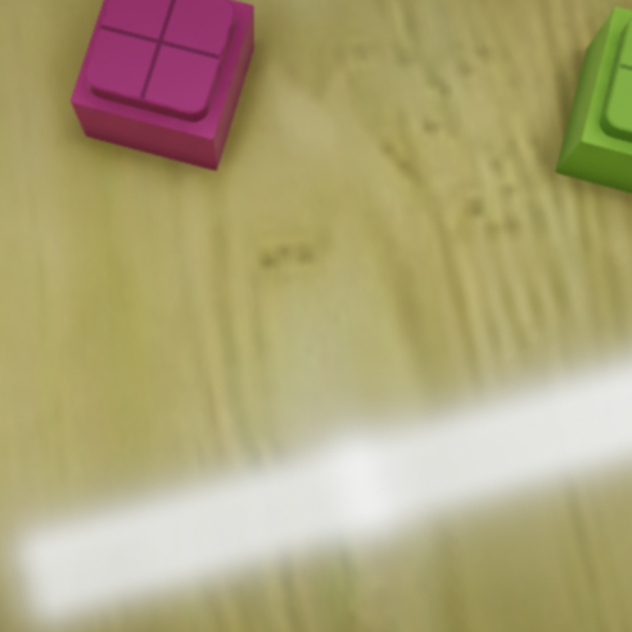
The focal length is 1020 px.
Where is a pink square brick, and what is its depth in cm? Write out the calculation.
Location: (138, 55)
Edge pixels: (87, 49), (241, 90)
Apparent size = √((241 − 87)² + (90 − 49)²) = 159 px
True size ≈ 3.6 cm
Depth = focal length × true size ÷ apparent size = 1020 × 3.6 ÷ 159 = 23.1 cm
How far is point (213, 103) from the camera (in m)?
0.215
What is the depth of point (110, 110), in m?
0.215
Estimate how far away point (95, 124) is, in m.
0.225
